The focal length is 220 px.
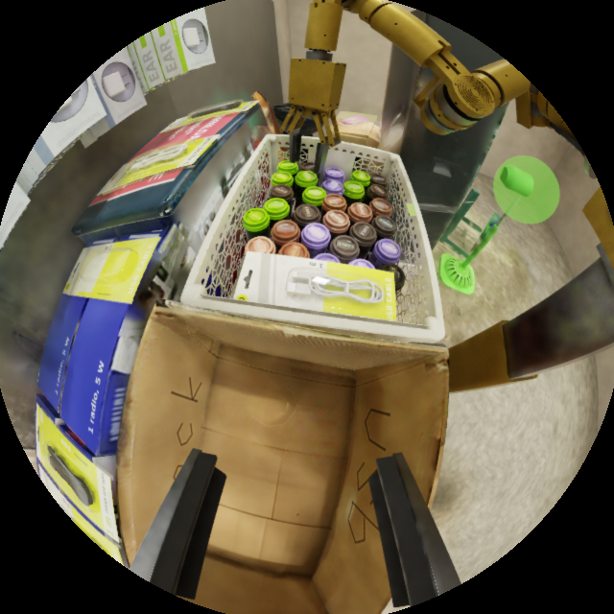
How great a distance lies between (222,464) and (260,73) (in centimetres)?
171.2

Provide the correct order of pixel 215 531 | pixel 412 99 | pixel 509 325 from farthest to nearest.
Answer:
pixel 412 99 → pixel 509 325 → pixel 215 531

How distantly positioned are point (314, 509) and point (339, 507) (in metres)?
0.041

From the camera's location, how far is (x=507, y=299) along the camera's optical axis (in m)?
1.211

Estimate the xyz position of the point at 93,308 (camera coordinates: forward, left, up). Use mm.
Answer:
(173, 256, -2)

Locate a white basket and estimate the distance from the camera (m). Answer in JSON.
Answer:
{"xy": [365, 327], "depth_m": 0.223}

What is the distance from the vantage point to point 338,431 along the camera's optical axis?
0.299 m

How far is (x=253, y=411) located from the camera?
31.5 centimetres

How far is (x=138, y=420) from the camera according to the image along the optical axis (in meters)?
0.162

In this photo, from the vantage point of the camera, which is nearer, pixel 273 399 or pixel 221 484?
pixel 221 484

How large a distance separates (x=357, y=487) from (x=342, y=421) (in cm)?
11.0

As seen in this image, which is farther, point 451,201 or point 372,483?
point 451,201

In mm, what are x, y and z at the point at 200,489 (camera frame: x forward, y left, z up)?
(55, 40, -69)

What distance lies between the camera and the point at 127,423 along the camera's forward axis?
0.145 meters

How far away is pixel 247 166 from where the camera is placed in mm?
326

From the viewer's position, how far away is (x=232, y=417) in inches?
12.22

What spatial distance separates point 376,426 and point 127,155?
2.191 feet

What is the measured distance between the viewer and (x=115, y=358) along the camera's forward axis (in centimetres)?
15.5
